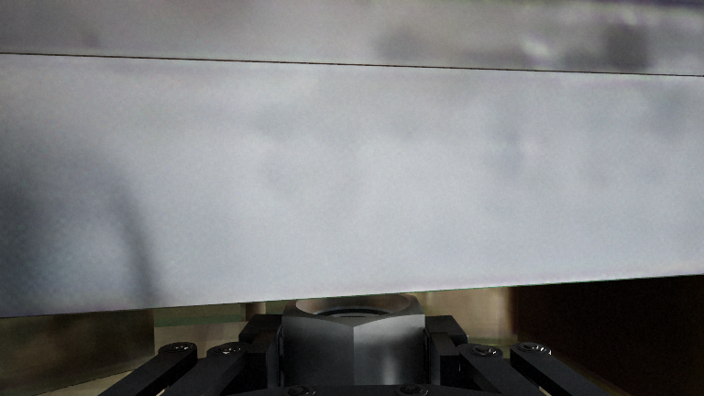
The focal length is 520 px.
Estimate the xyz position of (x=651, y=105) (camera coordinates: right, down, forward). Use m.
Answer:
(0.076, -0.023, 0.132)

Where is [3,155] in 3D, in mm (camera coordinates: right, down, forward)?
(-68, -8, 101)

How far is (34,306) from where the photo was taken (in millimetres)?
104

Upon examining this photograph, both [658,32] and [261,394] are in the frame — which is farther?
[658,32]

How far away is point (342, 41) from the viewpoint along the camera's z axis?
0.399ft

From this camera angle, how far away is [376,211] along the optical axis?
4.65 inches

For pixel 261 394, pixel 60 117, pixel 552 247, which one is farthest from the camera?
pixel 552 247

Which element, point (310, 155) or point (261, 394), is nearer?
point (261, 394)

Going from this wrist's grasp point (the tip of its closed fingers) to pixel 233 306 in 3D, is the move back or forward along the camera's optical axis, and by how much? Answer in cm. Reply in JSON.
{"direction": "forward", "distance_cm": 62.6}

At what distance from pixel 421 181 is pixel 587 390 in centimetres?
5.4

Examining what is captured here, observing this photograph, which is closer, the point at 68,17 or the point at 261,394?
the point at 261,394

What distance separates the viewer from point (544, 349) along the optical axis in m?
0.103

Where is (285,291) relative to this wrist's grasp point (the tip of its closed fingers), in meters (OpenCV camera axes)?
(-0.015, -0.017, -0.018)

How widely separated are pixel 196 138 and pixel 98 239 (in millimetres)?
28

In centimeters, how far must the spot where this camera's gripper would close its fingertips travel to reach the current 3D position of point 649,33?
11.4

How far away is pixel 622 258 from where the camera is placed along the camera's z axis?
0.133 meters

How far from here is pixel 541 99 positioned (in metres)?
0.125

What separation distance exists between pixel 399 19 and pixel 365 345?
0.076m

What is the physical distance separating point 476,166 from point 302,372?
0.062 metres

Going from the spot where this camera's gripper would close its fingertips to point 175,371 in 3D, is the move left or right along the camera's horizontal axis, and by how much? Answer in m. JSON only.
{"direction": "left", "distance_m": 0.033}

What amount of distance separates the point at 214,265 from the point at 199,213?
0.012 m

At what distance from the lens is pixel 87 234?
105 mm

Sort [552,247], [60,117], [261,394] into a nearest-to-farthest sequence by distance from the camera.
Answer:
[261,394], [60,117], [552,247]

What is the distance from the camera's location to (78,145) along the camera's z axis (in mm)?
104

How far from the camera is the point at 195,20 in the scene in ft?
0.376

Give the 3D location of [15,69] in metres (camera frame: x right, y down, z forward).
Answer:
(-0.065, -0.025, 0.101)
